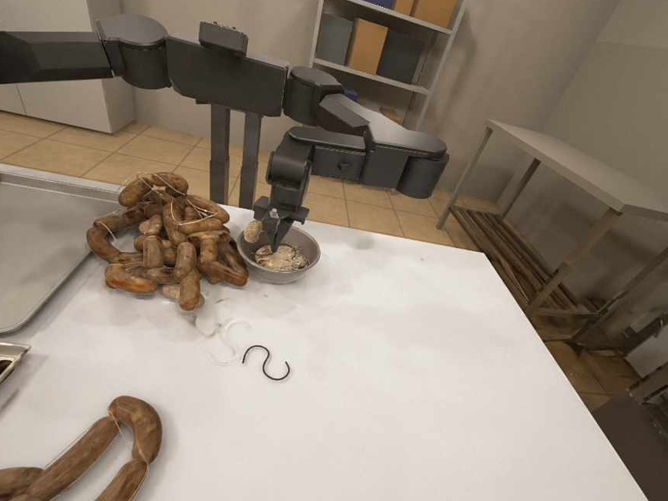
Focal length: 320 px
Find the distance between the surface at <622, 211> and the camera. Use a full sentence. Measured from the camera, the surface at <622, 211> is 137.7cm away.
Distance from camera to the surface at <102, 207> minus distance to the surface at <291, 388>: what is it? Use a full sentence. With the surface at <291, 388> set to zero depth, the surface at <102, 207> sits at 27.4cm.
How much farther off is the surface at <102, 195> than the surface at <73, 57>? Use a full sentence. Along the depth axis, the surface at <102, 195> lies beyond the surface at <73, 57> by 14.8cm.
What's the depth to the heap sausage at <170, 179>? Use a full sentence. The depth of the heap sausage at <170, 179> is 75.0cm.
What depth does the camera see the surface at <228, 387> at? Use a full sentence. Along the camera's viewing axis, the surface at <228, 387> is 52.2cm out.
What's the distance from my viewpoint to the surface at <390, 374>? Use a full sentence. From the viewpoint of this photo, the surface at <390, 374> is 61.5cm away.
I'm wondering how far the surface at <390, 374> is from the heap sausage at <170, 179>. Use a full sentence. The vector from the heap sausage at <170, 179> to the surface at <390, 374> has a length of 64.7cm.
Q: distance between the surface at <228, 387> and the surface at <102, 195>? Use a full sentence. The estimated distance from the surface at <102, 195> to the surface at <228, 387> is 64.2cm.
